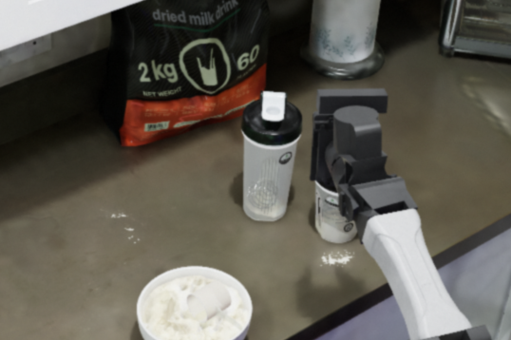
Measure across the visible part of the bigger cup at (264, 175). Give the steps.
Actual span ≈ 7.7 cm
Edges: (243, 175), (291, 177)
Span in pixels = √((291 - 243)² + (177 - 175)²) = 48 px
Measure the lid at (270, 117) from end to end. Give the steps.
Actual span ≈ 9.3 cm
Edges: (242, 115), (301, 121)
Span in pixels = √((301 - 242)² + (121 - 115)²) = 59 px
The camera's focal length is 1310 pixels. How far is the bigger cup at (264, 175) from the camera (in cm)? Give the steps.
Distance = focal length × actual span / span in pixels = 1310 × 7.7 / 48 = 210.1 cm
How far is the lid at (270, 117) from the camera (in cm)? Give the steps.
Distance = focal length × actual span / span in pixels = 1310 × 9.3 / 59 = 206.5 cm
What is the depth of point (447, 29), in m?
2.481
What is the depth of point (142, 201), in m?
2.142
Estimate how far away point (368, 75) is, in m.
2.456
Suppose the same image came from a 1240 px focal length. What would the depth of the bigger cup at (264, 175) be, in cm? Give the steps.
Distance = focal length × actual span / span in pixels = 1240 × 7.7 / 48 = 198.9 cm
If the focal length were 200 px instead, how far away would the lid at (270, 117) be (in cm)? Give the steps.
Distance = focal length × actual span / span in pixels = 200 × 9.3 / 59 = 31.5 cm
